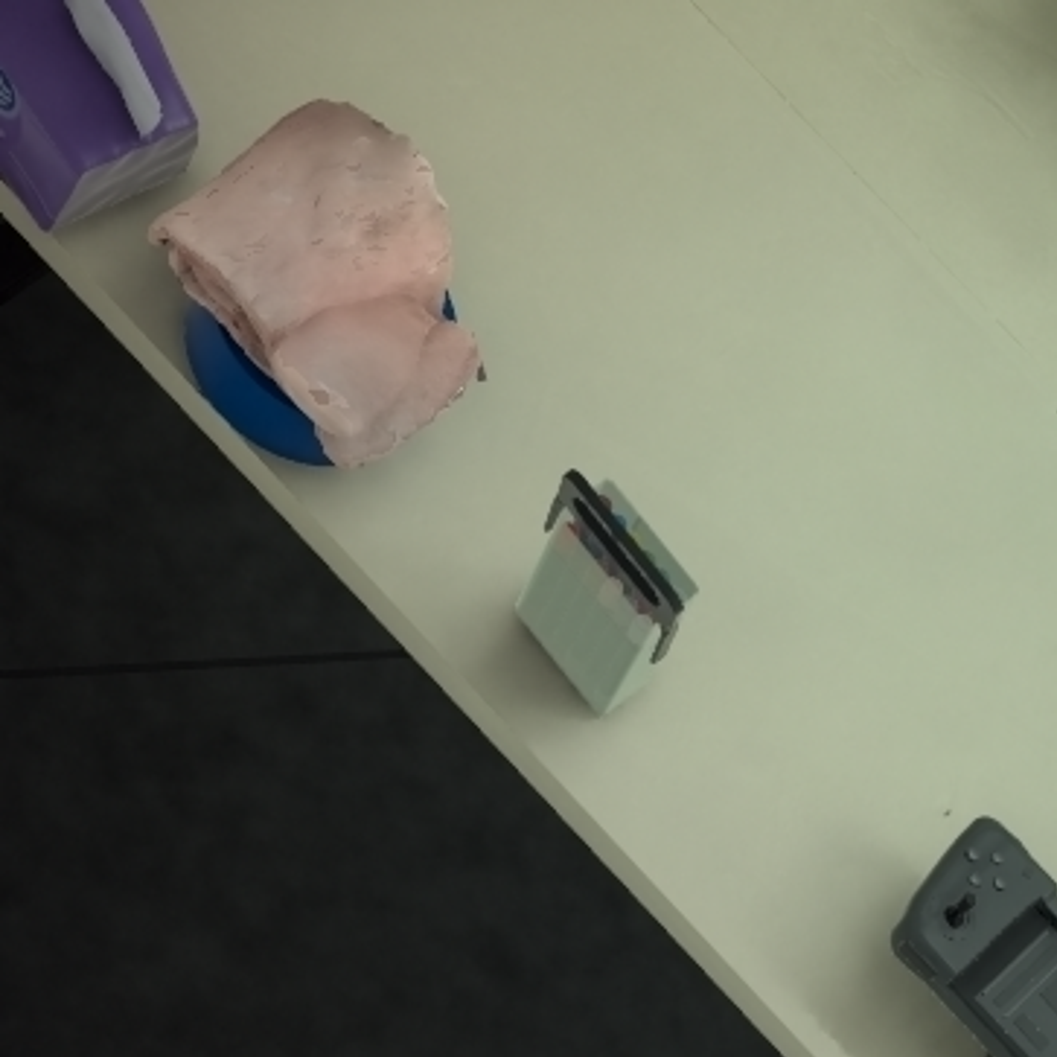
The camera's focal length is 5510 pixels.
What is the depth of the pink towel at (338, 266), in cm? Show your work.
True size ~ 14.8 cm
Endpoints: (247, 151), (450, 406)
Size in the image = sqrt((450 - 247)**2 + (406 - 151)**2) = 326 px
Depth = focal length * true size / size in the image = 5510 * 14.8 / 326 = 250.1 cm
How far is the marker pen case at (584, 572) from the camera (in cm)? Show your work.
True size ~ 8.1 cm
Endpoints: (544, 521), (657, 663)
Size in the image = sqrt((657 - 544)**2 + (663 - 521)**2) = 181 px
Depth = focal length * true size / size in the image = 5510 * 8.1 / 181 = 246.6 cm
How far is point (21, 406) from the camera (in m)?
3.385
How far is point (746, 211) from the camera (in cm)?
272.6
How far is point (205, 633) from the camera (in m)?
3.371
